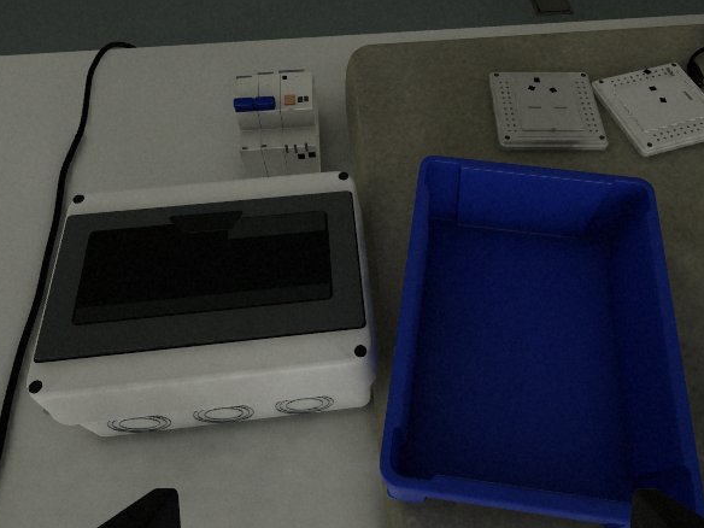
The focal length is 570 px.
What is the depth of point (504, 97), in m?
0.47
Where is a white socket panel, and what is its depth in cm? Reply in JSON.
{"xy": [646, 118], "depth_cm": 46.0}
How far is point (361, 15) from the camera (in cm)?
173.4
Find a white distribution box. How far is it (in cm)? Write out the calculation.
Position in the image: (218, 292)
Edges: (41, 320), (369, 284)
Span in the image = sqrt((369 - 41)^2 + (320 - 284)^2) = 330 px
Actual span: about 19.0 cm
Distance = focal length * actual span / span in the image = 570 * 19.0 / 330 = 32.8 cm
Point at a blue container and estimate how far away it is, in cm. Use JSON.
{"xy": [531, 321], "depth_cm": 35.9}
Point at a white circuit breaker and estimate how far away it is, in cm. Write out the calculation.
Position in the image: (269, 144)
Edges: (240, 126), (318, 120)
Span in the image = sqrt((318 - 240)^2 + (126 - 120)^2) = 78 px
Actual span: about 6.5 cm
Distance = focal length * actual span / span in the image = 570 * 6.5 / 78 = 47.5 cm
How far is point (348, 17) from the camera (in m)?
1.73
